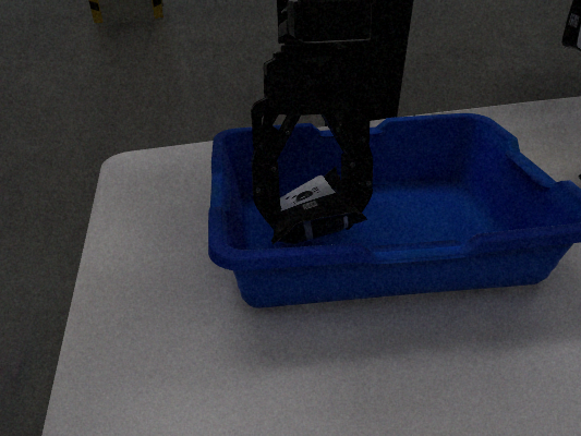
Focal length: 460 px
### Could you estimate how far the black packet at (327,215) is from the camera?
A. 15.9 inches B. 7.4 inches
A

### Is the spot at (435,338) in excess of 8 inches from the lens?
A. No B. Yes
B

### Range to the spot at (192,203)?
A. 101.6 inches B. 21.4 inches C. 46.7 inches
B

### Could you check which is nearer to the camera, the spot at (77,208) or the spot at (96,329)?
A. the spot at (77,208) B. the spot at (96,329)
B

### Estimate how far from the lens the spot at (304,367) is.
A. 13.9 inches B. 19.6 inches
A

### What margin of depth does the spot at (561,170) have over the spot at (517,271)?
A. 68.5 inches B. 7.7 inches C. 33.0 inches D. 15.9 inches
B

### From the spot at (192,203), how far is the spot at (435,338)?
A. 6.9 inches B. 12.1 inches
B

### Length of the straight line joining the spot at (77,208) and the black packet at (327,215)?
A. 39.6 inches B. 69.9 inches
B

